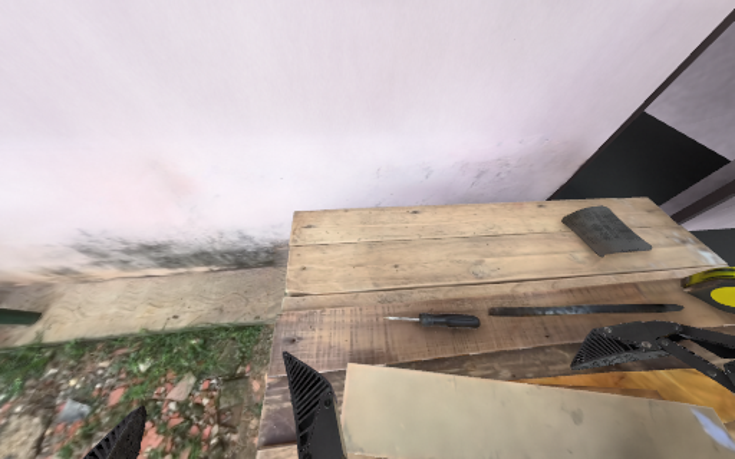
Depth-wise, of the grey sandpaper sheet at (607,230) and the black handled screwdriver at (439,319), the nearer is the black handled screwdriver.
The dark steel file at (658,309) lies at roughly 361 millimetres from the camera.
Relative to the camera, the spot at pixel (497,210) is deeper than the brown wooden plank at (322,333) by 186 millimetres.
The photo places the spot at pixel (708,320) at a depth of 357 millimetres.
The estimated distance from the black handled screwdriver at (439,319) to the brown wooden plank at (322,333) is 172 millimetres.
